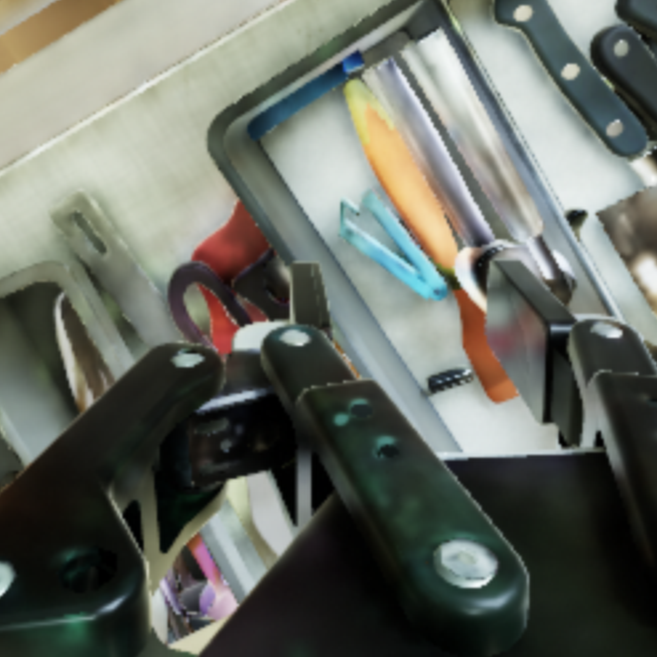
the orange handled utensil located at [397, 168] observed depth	12 in.
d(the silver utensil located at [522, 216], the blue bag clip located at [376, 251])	3 in.
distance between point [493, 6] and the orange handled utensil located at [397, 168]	3 in.
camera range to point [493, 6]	12 in.
